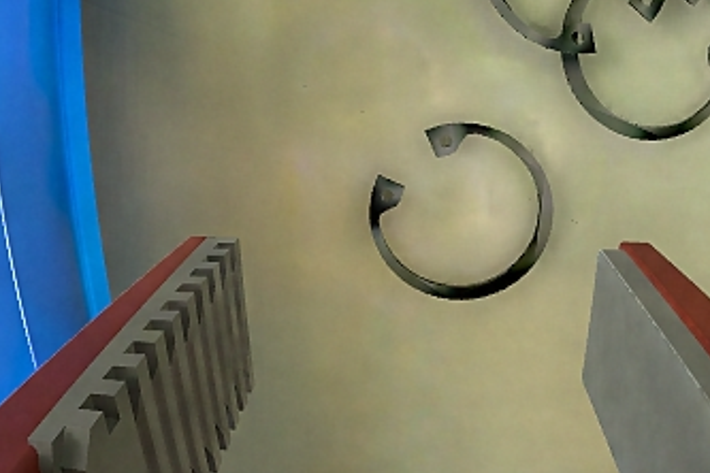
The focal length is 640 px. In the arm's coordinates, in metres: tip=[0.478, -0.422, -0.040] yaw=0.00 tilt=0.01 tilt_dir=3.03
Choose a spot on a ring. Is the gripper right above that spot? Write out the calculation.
Ring: pixel (544, 229)
Going straight down, the gripper lands at: (422, 205)
Offset right in the picture ≈ 0.024 m
Offset up in the picture ≈ -0.004 m
Picture right, in the arm's axes = (cos(yaw), sin(yaw)) = (cos(0.00), sin(0.00)) = (1.000, 0.000)
Picture up, in the arm's axes = (-sin(yaw), cos(yaw)) = (0.000, 1.000)
Move = offset right × picture right + offset up × picture up = 0.024 × (1.000, 0.000) + (-0.004) × (0.000, 1.000) = (0.024, -0.004) m
Goal = tip + move = (0.478, -0.422) + (0.024, -0.004) = (0.502, -0.426) m
Length of the move = √(0.024² + (-0.004)²) = 0.024 m
Lined up (within 0.02 m)? 0.024 ≥ 0.02, so no
